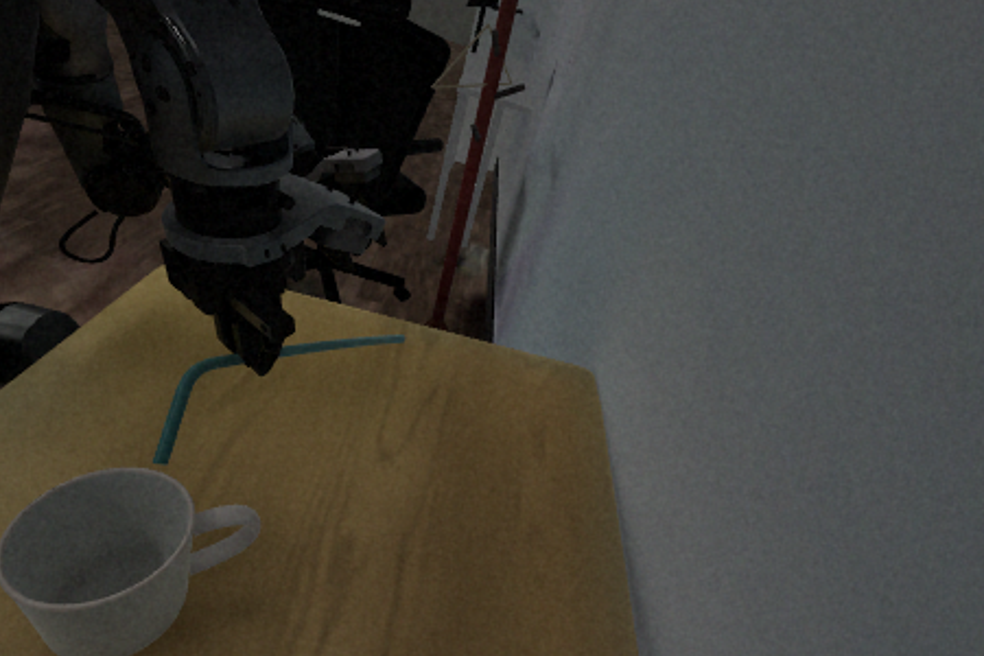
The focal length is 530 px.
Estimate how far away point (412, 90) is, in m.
1.49
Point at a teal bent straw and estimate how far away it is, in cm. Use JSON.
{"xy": [186, 385], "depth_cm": 30.0}
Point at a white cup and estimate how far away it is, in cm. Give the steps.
Position in the image: (119, 584)
Edges: (59, 485), (181, 607)
Span in pixels = sqrt((181 - 59)^2 + (607 - 485)^2) = 173 px
Real span ≈ 11.5 cm
Distance = focal length * real span / span in pixels = 530 * 11.5 / 173 = 35.2 cm
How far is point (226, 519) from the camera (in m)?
0.37
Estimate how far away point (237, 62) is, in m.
0.22
